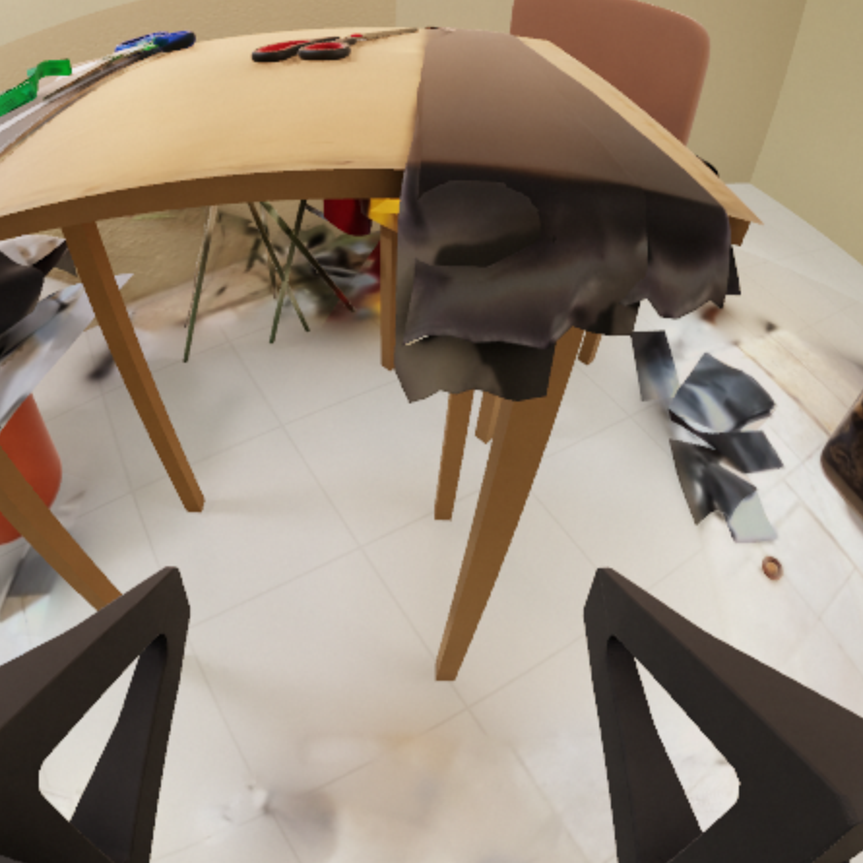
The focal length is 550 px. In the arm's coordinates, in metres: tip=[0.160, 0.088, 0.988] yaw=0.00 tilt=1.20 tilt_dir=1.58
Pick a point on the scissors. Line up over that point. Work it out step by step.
Scissors: at (340, 51)
Spot straight below the gripper: (385, 805)
Error right in the image ≈ -0.043 m
Error up in the image ≈ 0.414 m
Image right, in the arm's axes = (cos(yaw), sin(yaw)) = (cos(0.00), sin(0.00)) = (1.000, 0.000)
Image up, in the arm's axes = (-sin(yaw), cos(yaw)) = (0.000, 1.000)
Move = error right * image right + error up * image up = -0.043 * (1.000, 0.000) + 0.414 * (0.000, 1.000) = (-0.043, 0.414) m
Target = tip + move = (0.160, 0.088) + (-0.043, 0.414) = (0.117, 0.502) m
Length of the move = sqrt((-0.043)^2 + 0.414^2) = 0.416 m
Already lined up (within 0.02 m)? 0.416 >= 0.02, so no
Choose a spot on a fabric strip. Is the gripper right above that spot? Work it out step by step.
Fabric strip: at (592, 225)
Spot straight below the gripper: (385, 805)
Error right in the image ≈ 0.077 m
Error up in the image ≈ 0.147 m
Image right, in the arm's axes = (cos(yaw), sin(yaw)) = (cos(0.00), sin(0.00)) = (1.000, 0.000)
Image up, in the arm's axes = (-sin(yaw), cos(yaw)) = (0.000, 1.000)
Move = error right * image right + error up * image up = 0.077 * (1.000, 0.000) + 0.147 * (0.000, 1.000) = (0.077, 0.147) m
Target = tip + move = (0.160, 0.088) + (0.077, 0.147) = (0.237, 0.235) m
Length of the move = sqrt(0.077^2 + 0.147^2) = 0.166 m
Lined up (within 0.02 m)? 0.166 >= 0.02, so no
